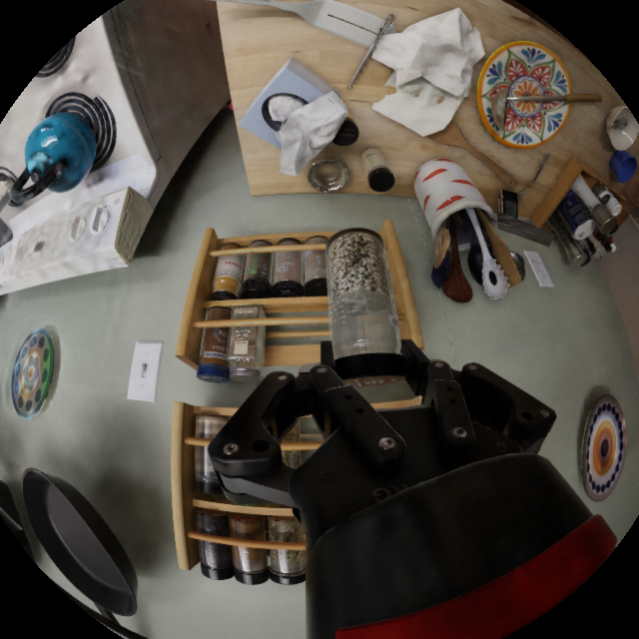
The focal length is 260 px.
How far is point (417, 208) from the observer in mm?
566

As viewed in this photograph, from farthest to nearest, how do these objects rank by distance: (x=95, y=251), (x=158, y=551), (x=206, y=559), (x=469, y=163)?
1. (x=469, y=163)
2. (x=95, y=251)
3. (x=158, y=551)
4. (x=206, y=559)

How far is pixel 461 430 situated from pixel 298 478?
5.4cm

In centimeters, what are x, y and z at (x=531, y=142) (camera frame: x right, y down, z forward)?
(48.6, -40.6, 34.6)

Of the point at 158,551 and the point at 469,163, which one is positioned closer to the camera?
the point at 158,551

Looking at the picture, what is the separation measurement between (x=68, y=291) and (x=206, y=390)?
1.788 ft

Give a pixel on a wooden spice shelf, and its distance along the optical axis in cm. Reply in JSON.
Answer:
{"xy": [205, 262], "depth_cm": 37.3}

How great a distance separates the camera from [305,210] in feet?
1.802

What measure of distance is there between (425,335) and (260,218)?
1.394ft

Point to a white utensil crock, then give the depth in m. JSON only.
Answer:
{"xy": [438, 179], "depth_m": 0.433}

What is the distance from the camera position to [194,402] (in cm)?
36.6

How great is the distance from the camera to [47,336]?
0.379m

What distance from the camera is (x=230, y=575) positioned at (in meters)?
0.202

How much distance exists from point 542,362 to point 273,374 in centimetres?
56.5

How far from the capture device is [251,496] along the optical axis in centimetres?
7.3

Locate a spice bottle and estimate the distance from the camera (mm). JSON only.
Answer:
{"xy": [351, 311], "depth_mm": 155}

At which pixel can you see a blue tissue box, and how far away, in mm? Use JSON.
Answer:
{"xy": [314, 108], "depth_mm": 270}

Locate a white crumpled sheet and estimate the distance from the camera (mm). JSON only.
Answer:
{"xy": [440, 60], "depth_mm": 246}

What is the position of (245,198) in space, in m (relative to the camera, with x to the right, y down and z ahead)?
(-0.185, -0.301, 0.575)

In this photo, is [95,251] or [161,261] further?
[161,261]

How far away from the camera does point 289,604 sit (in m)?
0.219

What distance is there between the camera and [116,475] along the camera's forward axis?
29.6 centimetres
